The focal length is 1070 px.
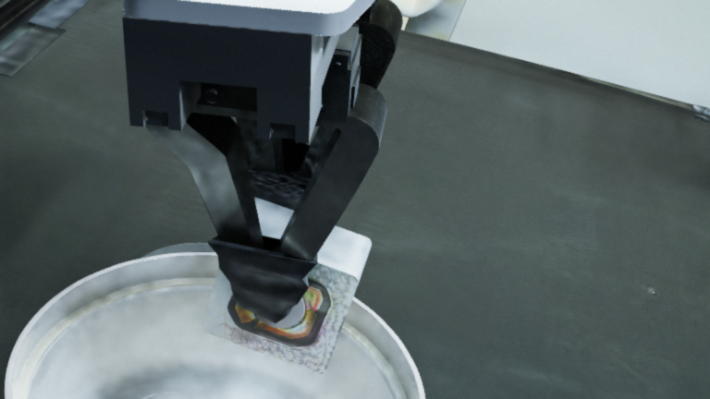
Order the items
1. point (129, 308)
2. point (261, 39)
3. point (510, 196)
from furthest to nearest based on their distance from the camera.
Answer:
point (510, 196)
point (129, 308)
point (261, 39)

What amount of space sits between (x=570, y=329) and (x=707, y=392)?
59 mm

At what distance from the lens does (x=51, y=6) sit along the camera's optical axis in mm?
610

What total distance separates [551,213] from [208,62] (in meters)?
0.350

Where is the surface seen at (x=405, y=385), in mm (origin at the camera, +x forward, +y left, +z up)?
(325, -15, -57)

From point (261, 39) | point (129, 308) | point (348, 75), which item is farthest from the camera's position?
point (129, 308)

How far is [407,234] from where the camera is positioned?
0.484 metres

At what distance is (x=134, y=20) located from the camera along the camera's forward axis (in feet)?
0.628

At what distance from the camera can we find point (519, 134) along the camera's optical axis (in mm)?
582

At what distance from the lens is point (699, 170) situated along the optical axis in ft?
1.917

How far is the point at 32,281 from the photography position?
412 mm

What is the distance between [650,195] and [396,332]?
0.637 feet

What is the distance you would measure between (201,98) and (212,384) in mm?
159

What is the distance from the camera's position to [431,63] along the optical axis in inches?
25.10

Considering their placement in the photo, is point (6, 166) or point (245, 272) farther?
point (6, 166)

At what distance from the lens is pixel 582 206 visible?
20.90 inches

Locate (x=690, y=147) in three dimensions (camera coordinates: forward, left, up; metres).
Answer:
(0.605, -0.190, 0.030)

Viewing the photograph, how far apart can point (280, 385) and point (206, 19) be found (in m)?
0.205

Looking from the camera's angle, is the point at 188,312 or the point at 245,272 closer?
the point at 245,272

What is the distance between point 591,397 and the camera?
413mm

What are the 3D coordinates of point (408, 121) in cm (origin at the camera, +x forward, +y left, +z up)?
(57.2, -2.9, 4.2)

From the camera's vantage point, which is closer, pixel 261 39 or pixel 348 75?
pixel 261 39

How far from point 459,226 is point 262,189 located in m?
0.198
